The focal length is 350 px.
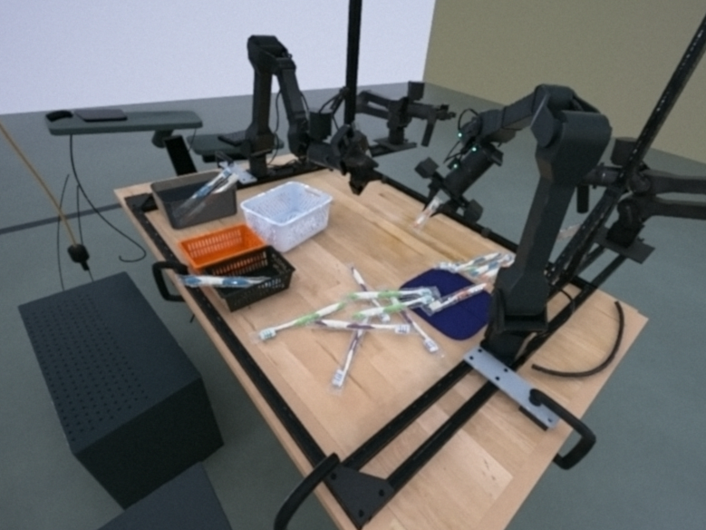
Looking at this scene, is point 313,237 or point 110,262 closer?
point 313,237

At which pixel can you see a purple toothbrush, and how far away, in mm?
(352, 348), 637 mm

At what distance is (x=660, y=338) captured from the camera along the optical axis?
1763mm

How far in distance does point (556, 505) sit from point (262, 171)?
1.458 meters

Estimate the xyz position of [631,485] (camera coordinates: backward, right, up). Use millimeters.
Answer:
(-1183, 981, -774)

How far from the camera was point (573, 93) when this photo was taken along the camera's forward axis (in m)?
0.498

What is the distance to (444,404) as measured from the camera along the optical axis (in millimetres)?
574

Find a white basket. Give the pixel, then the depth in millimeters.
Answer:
[277, 230], 839 millimeters

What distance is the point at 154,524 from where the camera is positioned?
72.5 cm

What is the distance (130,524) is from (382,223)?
2.917 feet

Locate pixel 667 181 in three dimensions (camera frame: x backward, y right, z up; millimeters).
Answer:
(-840, 775, 204)

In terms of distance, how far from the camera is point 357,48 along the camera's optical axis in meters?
1.149

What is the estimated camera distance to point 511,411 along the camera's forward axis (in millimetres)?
569

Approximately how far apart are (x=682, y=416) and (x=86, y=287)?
2365mm

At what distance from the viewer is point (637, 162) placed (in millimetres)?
659

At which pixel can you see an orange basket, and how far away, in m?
[239, 248], 0.882 m

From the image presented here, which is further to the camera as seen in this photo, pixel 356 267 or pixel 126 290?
pixel 126 290

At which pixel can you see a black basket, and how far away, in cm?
[239,301], 70.2 cm

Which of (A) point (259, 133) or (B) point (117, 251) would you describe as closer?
(A) point (259, 133)

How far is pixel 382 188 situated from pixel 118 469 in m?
1.098

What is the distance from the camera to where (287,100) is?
2.972 ft
